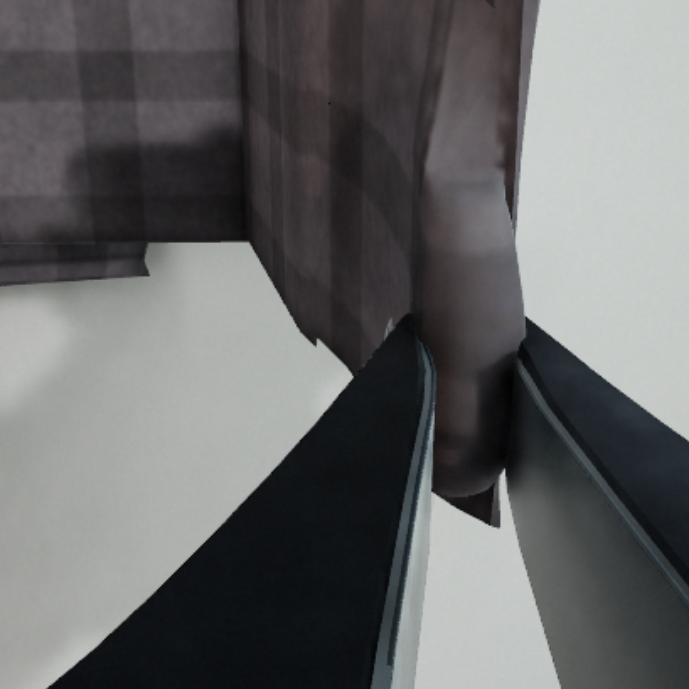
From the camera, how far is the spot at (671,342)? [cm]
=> 42.3 cm.
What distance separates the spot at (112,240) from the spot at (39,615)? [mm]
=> My estimate is 151 mm.
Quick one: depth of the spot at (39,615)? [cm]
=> Roughly 35.2 cm.
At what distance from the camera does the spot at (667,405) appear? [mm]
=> Estimated at 439 mm.
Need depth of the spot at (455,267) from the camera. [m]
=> Looks like 0.116 m.
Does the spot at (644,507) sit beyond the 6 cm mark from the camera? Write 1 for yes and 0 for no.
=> 1
